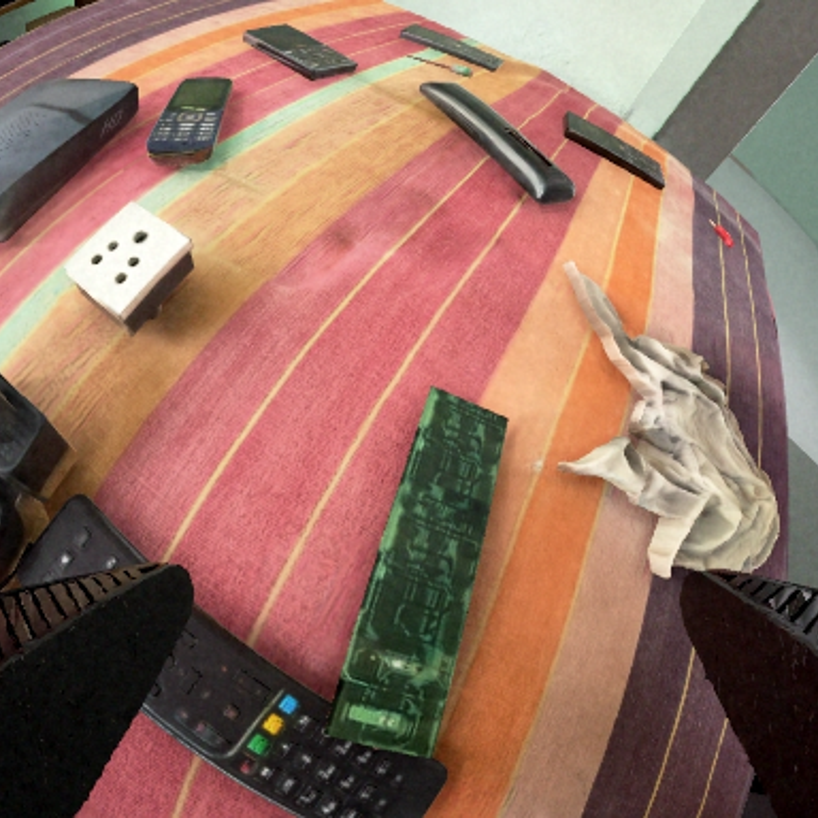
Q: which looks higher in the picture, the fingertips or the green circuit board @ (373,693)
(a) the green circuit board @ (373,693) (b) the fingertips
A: b
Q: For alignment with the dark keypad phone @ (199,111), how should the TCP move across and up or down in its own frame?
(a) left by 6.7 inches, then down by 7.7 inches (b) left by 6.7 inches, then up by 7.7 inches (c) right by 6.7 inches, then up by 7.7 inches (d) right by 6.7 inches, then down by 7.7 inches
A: b
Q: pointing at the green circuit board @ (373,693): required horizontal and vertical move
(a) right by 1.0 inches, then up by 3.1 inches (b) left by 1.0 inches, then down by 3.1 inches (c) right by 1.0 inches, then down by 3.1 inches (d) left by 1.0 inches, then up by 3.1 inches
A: b
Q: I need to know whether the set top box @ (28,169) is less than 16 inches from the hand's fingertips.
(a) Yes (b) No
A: a
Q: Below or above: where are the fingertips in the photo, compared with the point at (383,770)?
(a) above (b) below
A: a
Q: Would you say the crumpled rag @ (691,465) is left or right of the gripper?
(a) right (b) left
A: a
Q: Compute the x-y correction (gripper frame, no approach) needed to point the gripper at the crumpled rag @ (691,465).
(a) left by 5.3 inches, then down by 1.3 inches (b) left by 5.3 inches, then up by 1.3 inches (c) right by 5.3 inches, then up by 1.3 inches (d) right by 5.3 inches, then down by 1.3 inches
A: d
